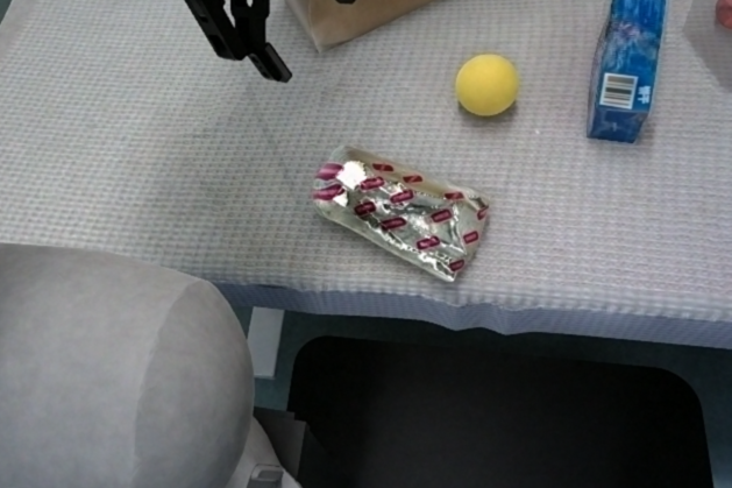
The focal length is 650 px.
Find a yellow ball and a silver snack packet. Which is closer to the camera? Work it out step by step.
Yellow ball: at (497, 86), depth ≈ 64.8 cm
Silver snack packet: at (441, 237), depth ≈ 58.9 cm
Compare the depths: 58.9 < 64.8
Answer: silver snack packet
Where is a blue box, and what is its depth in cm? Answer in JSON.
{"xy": [632, 55], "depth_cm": 64.1}
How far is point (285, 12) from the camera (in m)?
0.84
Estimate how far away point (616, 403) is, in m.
1.04
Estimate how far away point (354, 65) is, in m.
0.77
